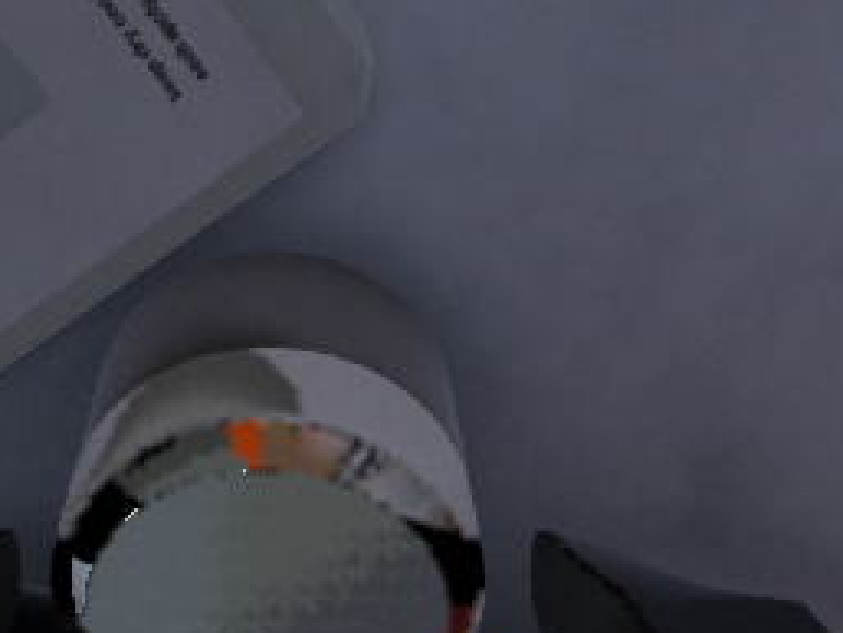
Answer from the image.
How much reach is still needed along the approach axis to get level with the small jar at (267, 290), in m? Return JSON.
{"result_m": 0.009}
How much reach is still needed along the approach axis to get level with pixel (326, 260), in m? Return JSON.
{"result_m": 0.018}
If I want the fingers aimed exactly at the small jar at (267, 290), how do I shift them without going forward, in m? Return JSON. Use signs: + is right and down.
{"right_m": -0.001, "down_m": -0.025}
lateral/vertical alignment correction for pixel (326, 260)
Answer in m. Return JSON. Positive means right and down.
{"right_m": 0.005, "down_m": -0.026}
